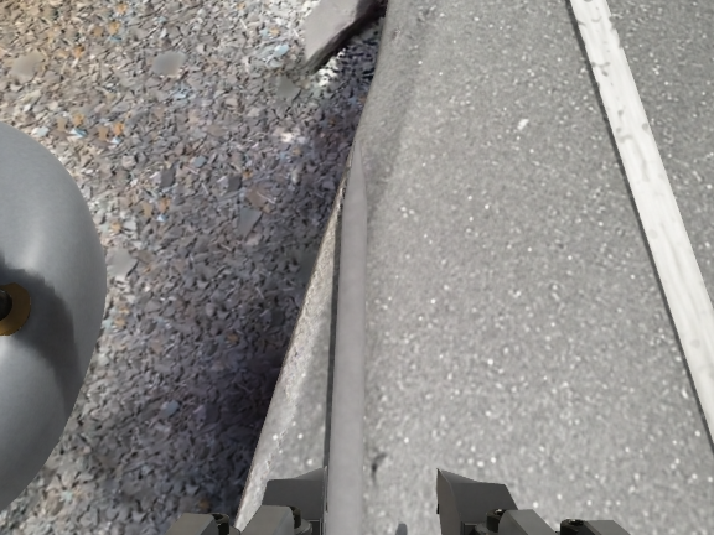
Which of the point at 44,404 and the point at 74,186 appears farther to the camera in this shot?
the point at 74,186

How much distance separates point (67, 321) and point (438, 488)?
93.7 cm

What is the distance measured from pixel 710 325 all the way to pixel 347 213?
11.8 cm

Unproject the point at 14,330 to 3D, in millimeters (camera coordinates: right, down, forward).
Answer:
(-389, 71, 1013)

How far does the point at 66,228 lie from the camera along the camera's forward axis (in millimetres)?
1094

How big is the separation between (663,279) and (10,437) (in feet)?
2.959

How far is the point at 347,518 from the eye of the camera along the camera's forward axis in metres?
0.244

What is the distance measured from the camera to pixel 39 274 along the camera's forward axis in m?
1.049

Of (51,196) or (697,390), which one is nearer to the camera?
(697,390)

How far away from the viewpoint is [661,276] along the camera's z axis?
284 mm

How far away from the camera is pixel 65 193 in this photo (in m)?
1.119

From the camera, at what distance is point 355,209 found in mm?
286

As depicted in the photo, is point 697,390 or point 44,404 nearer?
point 697,390

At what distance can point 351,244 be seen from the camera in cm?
28.1

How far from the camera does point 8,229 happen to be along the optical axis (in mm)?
1063

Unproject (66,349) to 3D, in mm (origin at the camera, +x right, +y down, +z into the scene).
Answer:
(-356, 101, 1092)

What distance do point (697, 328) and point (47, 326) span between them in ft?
2.959
